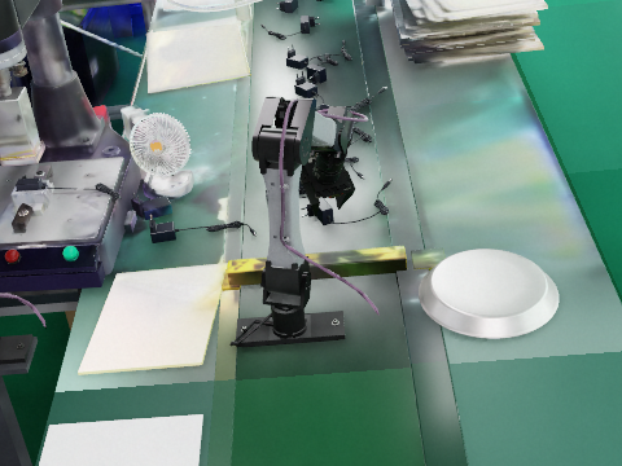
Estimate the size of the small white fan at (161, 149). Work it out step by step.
Physical span ≈ 21.3 cm
Edge pixels: (150, 114), (177, 197)
Span in pixels = √((177 - 150)² + (197 - 114)²) = 87 px
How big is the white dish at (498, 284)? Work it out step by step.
Physical span ≈ 26.3 cm
Edge pixels: (418, 293), (558, 293)
Span in pixels = 558 - 418 = 140 px
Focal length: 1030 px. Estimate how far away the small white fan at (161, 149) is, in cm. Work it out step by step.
Distance = focal length × physical span / span in pixels = 1030 × 21.3 / 87 = 252.2 cm
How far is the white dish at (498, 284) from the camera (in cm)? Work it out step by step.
Distance = focal length × physical span / span in pixels = 1030 × 26.3 / 140 = 193.5 cm
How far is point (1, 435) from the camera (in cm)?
213.0
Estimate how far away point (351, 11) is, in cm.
327.0
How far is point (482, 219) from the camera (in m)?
2.226
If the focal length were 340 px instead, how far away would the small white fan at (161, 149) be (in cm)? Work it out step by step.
Distance = focal length × physical span / span in pixels = 340 × 21.3 / 87 = 83.2 cm
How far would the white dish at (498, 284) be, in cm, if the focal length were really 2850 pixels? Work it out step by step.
Distance = focal length × physical span / span in pixels = 2850 × 26.3 / 140 = 535.4 cm
